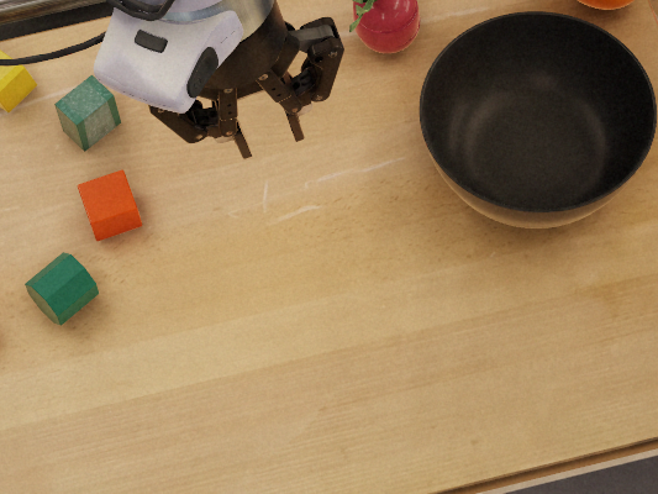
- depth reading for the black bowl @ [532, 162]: 1.47 m.
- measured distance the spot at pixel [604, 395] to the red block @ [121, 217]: 0.37 m.
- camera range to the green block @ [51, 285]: 1.40 m.
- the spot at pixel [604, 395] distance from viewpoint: 1.38 m.
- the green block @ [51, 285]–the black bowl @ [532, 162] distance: 0.37 m.
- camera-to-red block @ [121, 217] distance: 1.44 m.
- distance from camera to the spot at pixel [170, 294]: 1.43 m.
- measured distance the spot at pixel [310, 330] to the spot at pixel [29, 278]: 0.21 m.
